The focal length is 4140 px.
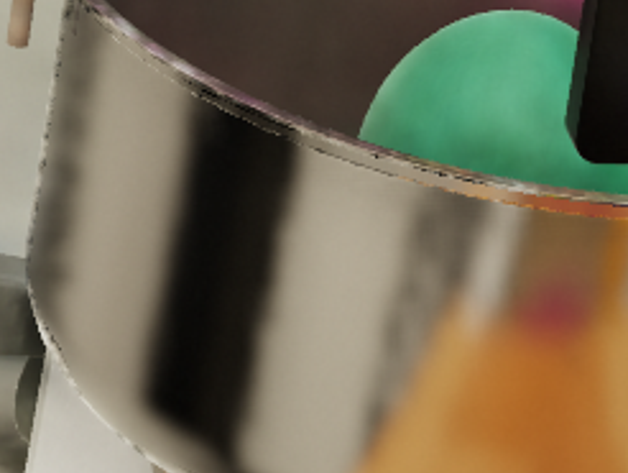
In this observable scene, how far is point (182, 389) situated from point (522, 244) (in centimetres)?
5.1

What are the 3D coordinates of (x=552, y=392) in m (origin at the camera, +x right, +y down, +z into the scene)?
(0.029, 0.019, 0.506)

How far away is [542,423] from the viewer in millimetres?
508

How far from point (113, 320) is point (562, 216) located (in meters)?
0.066

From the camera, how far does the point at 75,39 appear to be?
0.531 m

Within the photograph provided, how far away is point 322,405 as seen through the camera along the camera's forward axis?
0.510m

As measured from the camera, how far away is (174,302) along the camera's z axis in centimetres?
51.7

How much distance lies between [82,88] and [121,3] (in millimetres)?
52

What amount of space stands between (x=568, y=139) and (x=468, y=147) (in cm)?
1.3

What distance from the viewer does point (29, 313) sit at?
1.591m

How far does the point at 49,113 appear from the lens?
545 millimetres

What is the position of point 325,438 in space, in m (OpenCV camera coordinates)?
(0.001, 0.025, 0.512)

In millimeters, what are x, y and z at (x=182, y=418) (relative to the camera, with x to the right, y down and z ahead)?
(-17, 23, 521)

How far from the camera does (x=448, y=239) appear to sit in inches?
19.54

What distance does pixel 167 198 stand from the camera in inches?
20.23

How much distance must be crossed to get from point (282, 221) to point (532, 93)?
5.1 cm

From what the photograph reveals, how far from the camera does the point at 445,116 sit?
1.776ft
